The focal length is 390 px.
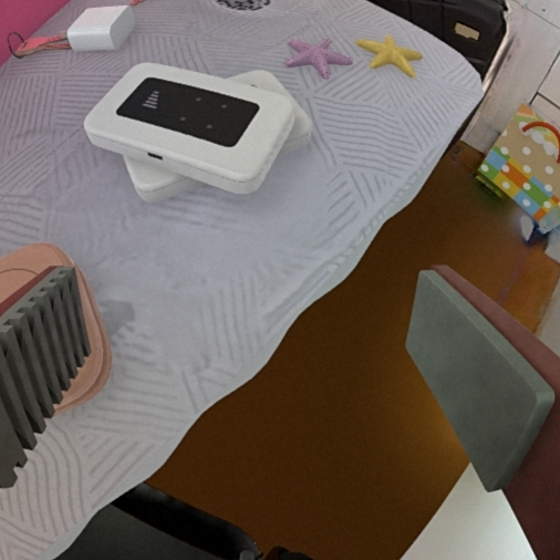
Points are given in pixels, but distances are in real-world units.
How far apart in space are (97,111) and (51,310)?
0.486ft

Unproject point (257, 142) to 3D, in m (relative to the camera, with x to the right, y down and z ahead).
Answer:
(-0.009, -0.060, 0.161)

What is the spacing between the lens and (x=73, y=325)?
6.7 centimetres

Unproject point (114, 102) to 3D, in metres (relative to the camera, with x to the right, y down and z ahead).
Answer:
(-0.081, -0.090, 0.168)

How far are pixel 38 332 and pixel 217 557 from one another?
39.8cm

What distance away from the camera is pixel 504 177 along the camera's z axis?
903mm

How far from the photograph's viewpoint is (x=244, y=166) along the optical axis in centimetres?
15.5

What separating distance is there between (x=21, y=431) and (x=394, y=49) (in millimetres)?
284

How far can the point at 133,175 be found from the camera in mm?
168

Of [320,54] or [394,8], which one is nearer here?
[320,54]

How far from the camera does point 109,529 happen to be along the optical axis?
0.330 metres

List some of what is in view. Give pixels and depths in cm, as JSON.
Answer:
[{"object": "white pocket wifi router", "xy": [169, 107], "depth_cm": 16.7}, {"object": "gift box", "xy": [522, 148], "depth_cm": 79.9}, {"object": "purple starfish", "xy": [310, 56], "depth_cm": 22.2}, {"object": "white charger plug", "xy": [96, 33], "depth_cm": 21.0}]

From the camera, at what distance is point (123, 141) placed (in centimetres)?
15.9

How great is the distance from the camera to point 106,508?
1.113 ft

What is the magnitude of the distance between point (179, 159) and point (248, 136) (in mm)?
32

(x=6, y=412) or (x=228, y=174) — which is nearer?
(x=6, y=412)

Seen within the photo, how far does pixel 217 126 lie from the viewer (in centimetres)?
16.3

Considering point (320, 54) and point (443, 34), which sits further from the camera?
point (443, 34)
